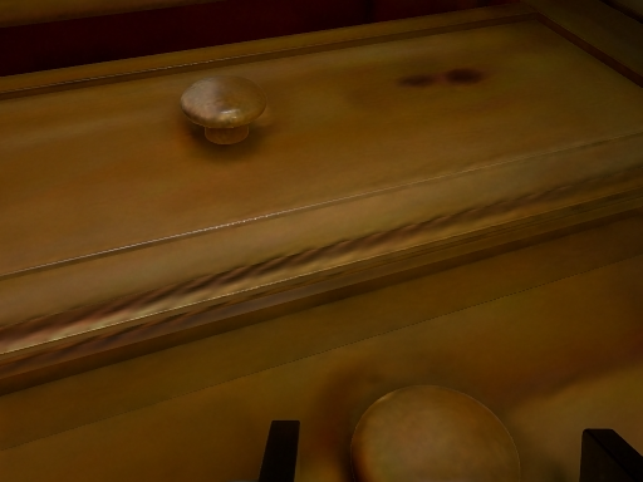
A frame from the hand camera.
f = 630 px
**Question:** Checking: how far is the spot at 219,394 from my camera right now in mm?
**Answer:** Somewhere near 194 millimetres.

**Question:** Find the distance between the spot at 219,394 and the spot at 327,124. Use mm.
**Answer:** I get 194 millimetres.

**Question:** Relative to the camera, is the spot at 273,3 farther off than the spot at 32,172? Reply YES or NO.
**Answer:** YES.

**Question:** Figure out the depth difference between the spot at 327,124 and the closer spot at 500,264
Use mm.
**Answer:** The spot at 327,124 sits 101 millimetres further back.

